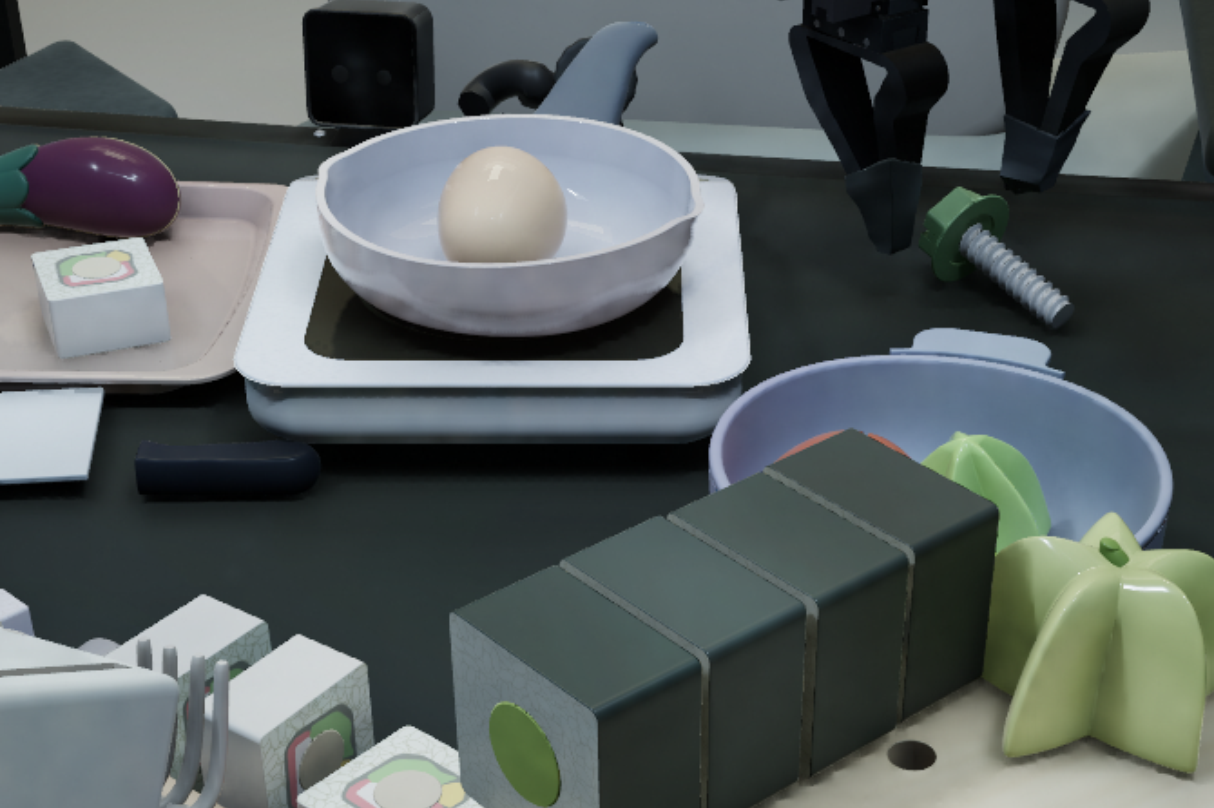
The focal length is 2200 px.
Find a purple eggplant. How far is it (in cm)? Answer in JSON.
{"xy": [40, 176], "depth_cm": 77.4}
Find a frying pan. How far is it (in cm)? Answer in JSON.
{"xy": [381, 259], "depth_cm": 63.5}
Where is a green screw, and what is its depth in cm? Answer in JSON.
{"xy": [966, 216], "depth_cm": 75.1}
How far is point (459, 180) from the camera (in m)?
0.663
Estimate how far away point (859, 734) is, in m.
0.377
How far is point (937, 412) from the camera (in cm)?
63.0
